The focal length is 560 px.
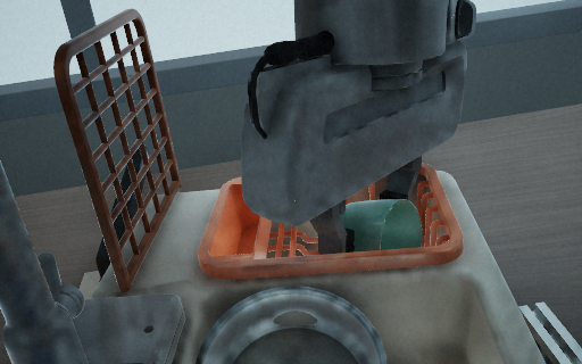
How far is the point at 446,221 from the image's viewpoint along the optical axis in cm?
34.6

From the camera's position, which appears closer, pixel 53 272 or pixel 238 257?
pixel 53 272

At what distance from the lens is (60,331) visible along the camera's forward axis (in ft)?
0.716

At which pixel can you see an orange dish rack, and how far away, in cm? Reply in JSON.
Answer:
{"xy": [227, 243], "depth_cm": 39.5}

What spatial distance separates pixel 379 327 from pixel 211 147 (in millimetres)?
1202

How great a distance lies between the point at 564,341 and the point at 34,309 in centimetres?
32.5

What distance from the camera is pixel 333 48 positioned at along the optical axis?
30.1 centimetres

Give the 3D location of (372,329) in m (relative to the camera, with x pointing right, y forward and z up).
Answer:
(0.043, 0.298, -0.078)

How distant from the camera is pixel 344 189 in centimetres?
31.3

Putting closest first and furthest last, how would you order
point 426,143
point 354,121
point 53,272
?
point 53,272, point 354,121, point 426,143

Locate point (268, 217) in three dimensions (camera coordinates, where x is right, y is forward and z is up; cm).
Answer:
(-1.2, 29.5, -1.9)

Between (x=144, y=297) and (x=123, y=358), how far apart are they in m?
0.046

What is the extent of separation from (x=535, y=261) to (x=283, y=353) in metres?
0.275

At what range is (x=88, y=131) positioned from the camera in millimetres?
1431

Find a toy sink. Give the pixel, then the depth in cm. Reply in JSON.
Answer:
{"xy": [175, 305], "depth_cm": 29.2}

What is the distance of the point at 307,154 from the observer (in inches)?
11.01

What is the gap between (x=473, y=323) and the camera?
30.6 centimetres

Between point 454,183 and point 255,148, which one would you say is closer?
point 255,148

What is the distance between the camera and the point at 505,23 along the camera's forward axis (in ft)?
4.366
